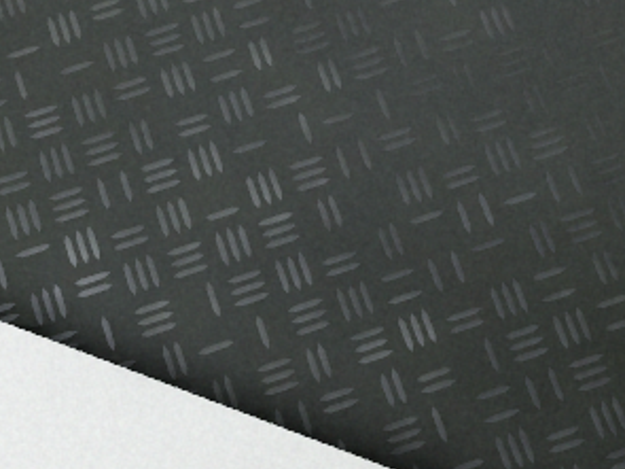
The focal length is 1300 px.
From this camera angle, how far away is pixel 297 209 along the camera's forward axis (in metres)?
0.235

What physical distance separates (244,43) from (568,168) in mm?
64

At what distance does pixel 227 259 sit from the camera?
234 millimetres

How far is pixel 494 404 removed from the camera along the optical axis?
225mm

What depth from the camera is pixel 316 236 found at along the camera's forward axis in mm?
234

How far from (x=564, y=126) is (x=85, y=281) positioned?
9.1cm

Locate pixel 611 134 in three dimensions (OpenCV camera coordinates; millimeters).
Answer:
(54, -18, 234)

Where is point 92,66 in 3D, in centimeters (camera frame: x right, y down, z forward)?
(-4.1, -3.1, 24.4)

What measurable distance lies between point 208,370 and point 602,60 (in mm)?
91

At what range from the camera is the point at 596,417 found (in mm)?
223

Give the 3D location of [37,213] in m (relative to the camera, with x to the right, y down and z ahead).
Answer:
(-0.050, -0.004, 0.238)

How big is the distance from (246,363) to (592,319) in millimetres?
61

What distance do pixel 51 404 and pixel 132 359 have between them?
0.052 feet

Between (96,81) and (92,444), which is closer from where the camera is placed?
(92,444)

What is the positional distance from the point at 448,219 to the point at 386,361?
0.028m

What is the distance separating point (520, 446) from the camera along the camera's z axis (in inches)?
8.78

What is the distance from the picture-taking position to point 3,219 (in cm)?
23.8

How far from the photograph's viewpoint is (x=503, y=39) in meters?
0.240

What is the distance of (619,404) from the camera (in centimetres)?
22.3
